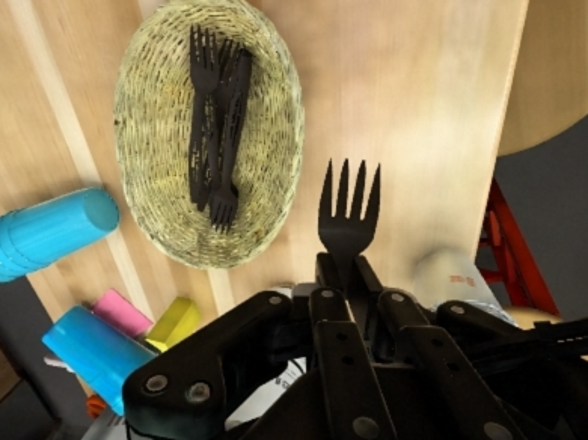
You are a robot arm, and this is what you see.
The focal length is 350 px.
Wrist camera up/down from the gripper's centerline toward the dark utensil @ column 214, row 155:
up
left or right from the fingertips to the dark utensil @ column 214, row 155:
left
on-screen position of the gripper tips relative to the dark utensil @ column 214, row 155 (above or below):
below
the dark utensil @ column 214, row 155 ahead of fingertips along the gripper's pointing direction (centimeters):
17.3
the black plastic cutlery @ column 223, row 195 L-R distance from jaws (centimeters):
left: 8.3
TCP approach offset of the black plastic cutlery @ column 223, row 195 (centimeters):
18.4
